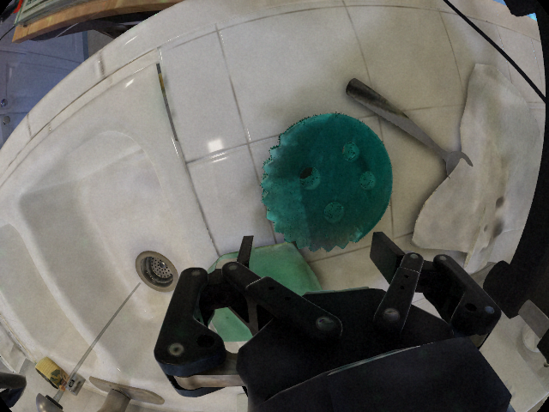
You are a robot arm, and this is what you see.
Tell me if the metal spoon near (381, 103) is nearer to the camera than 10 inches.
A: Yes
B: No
A

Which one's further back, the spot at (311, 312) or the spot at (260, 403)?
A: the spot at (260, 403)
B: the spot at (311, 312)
B

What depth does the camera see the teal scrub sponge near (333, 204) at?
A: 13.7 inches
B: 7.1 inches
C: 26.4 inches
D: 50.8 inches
B

